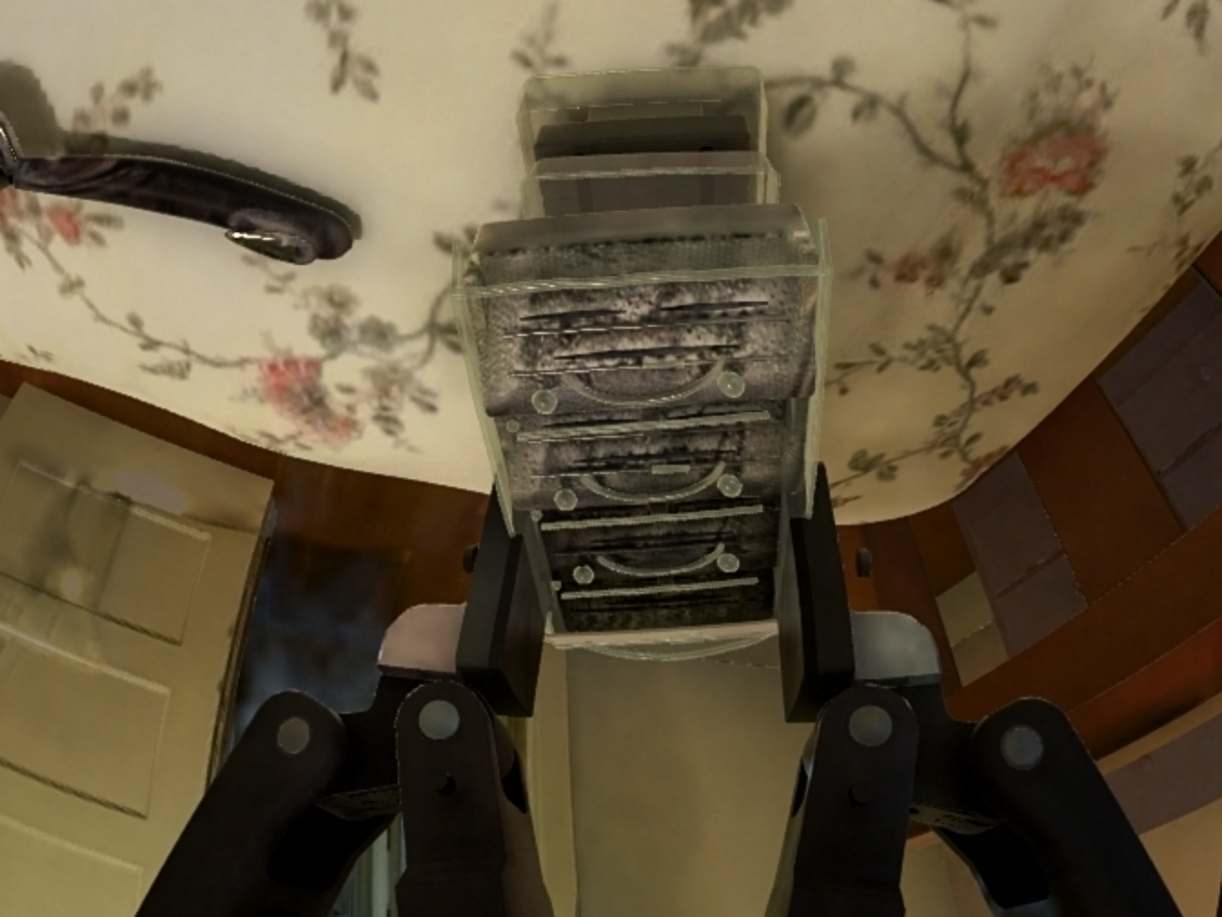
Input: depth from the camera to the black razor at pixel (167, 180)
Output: Approximately 4.6in
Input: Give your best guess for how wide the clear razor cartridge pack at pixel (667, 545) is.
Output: Approximately 1.7in
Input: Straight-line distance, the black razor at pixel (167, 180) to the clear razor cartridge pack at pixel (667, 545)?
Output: Approximately 5.3in
